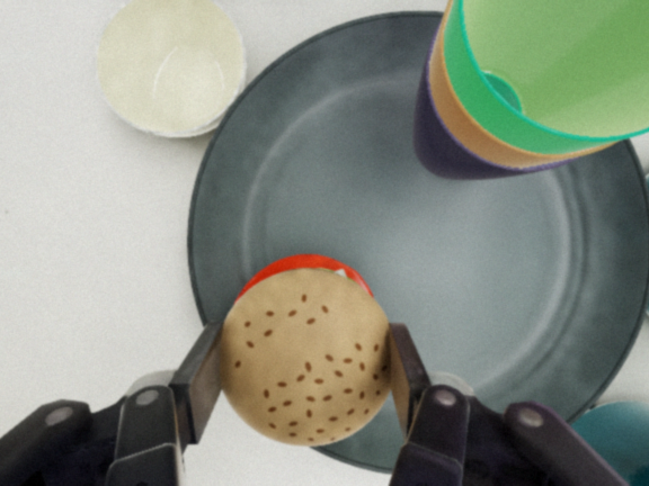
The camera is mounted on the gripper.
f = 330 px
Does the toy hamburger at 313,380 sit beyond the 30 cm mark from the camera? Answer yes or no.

no

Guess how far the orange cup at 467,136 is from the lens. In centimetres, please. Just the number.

12.3

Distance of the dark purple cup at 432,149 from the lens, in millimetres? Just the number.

158

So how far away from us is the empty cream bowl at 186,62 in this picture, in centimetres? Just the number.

21.7

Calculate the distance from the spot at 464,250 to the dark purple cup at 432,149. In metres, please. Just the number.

0.080

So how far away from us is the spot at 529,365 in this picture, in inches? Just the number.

7.9

